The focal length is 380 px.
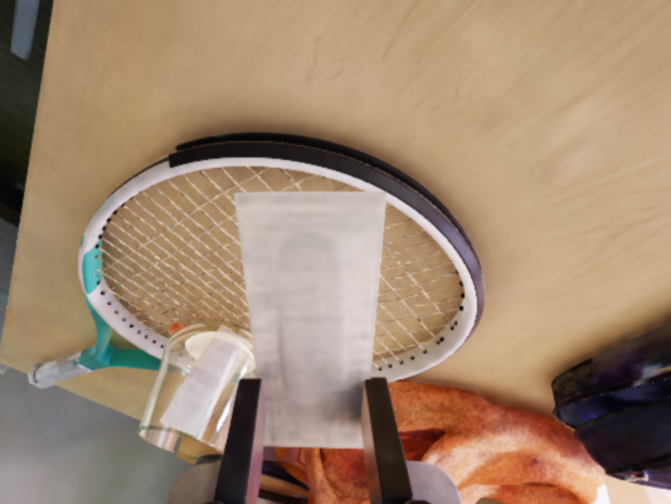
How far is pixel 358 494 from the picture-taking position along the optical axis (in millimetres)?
354

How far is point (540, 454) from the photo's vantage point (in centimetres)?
35.6

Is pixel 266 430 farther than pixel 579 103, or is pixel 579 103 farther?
pixel 579 103

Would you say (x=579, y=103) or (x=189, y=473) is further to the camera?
(x=579, y=103)

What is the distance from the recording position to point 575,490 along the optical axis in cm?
35.6

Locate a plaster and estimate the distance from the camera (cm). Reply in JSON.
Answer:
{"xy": [290, 256], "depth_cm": 9.7}

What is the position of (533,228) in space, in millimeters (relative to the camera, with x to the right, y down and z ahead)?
(112, -13, 226)

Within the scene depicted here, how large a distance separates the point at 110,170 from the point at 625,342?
0.379 m

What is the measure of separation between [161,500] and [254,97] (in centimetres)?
165.6

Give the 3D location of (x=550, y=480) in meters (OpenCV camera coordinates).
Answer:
(0.192, 0.205, 0.358)

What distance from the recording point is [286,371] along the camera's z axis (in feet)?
0.385

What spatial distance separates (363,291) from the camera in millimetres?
103

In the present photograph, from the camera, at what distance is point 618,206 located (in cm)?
20.7

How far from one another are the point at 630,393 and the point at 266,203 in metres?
0.373

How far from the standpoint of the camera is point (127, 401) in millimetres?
669

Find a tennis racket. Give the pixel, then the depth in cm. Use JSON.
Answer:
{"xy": [189, 155], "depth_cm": 20.2}

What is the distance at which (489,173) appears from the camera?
204 millimetres

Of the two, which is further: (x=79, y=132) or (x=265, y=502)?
(x=265, y=502)

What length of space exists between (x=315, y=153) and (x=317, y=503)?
403 millimetres
